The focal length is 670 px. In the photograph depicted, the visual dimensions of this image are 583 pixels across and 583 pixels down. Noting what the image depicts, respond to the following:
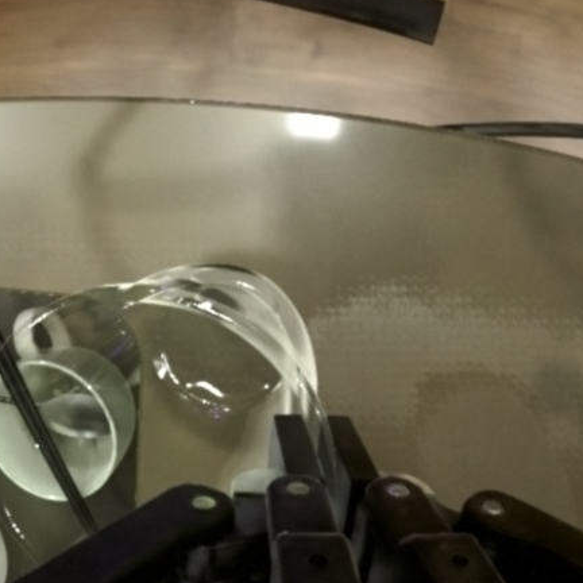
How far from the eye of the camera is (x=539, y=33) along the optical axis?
3.605 feet

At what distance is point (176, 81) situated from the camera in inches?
45.98

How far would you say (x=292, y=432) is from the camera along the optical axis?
15.2 cm

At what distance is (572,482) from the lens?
0.304 metres

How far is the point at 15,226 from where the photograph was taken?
0.981 feet

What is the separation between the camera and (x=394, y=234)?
28.7 cm

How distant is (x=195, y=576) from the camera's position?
0.361 feet
